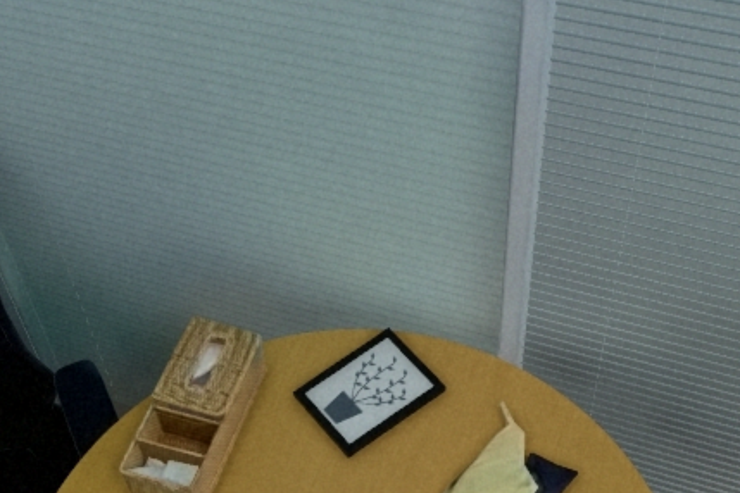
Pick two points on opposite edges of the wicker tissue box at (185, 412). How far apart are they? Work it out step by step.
True size ≈ 15.5 cm
Edge pixels: (151, 397), (237, 436)
Apparent size = √((237 − 151)² + (436 − 397)²) = 94 px
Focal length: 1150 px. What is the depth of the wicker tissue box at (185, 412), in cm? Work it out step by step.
Depth = focal length × true size ÷ apparent size = 1150 × 15.5 ÷ 94 = 189.6 cm
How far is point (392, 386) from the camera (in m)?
1.930
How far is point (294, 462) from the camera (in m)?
1.855
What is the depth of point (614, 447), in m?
1.842
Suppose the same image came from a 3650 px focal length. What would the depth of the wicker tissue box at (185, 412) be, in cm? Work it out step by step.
Depth = focal length × true size ÷ apparent size = 3650 × 15.5 ÷ 94 = 601.9 cm
